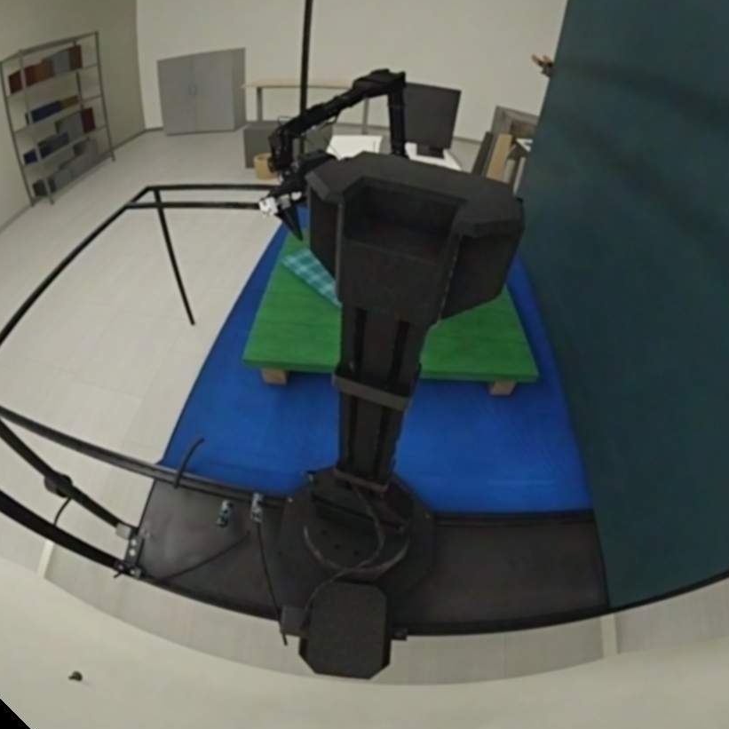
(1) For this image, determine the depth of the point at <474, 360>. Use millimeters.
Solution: 594 mm
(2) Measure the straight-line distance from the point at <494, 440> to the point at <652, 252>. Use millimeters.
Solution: 409 mm
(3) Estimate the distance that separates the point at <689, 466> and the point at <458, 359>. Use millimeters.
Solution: 395 mm
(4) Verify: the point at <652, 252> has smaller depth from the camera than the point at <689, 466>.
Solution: No
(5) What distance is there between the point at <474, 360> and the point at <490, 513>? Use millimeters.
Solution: 251 mm
